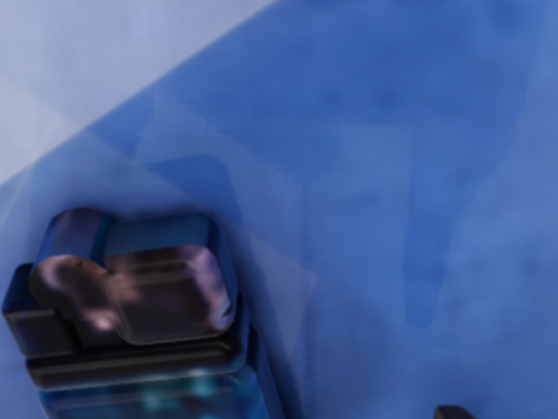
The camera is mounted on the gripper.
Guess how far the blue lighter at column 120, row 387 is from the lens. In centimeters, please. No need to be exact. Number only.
12
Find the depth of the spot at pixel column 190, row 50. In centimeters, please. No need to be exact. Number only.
10
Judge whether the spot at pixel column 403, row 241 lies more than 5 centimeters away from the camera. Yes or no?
Yes.
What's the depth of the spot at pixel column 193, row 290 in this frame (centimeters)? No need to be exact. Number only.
11
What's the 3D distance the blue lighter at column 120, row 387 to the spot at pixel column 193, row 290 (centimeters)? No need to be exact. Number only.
2
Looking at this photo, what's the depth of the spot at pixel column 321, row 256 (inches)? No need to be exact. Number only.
5
